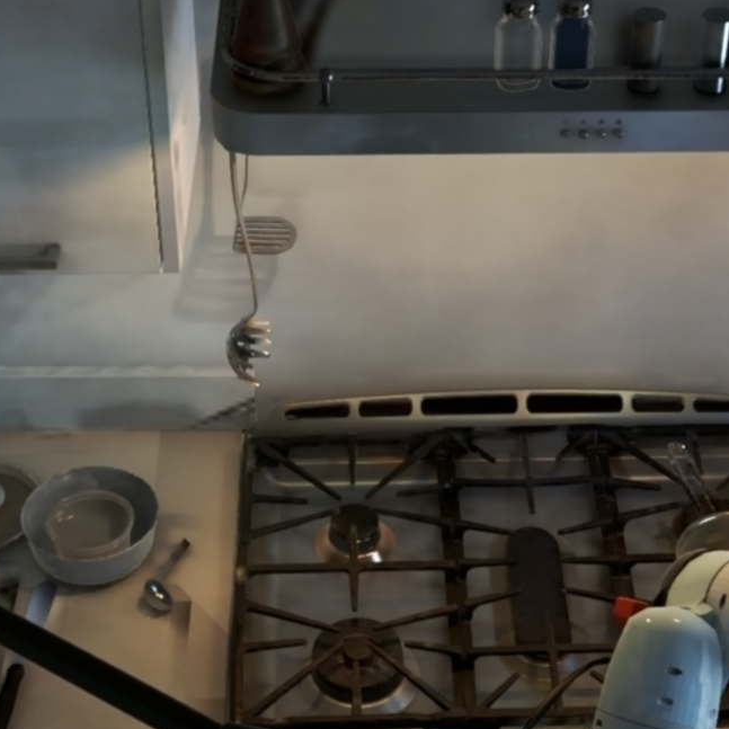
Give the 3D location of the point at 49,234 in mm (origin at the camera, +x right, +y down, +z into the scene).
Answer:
(-349, -144, 1982)

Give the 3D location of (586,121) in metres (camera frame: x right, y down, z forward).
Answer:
(0.216, -0.237, 1.723)

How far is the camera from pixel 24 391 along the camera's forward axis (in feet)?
8.284

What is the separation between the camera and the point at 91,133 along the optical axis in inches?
74.82

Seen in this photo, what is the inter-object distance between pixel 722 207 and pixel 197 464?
809 millimetres

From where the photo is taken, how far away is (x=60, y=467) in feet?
8.251

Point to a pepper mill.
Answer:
[259, 7]

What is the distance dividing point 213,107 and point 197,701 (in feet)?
2.610

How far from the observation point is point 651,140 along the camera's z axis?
1.738 metres

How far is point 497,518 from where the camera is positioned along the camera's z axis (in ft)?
8.108

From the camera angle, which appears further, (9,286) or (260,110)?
(9,286)

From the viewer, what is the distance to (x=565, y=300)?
2471 millimetres

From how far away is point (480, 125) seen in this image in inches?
67.89

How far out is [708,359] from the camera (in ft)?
8.337

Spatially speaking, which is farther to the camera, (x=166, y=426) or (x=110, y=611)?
(x=166, y=426)

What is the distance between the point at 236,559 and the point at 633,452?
56.6 centimetres

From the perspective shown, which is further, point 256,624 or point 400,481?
point 400,481

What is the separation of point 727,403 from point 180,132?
937 millimetres
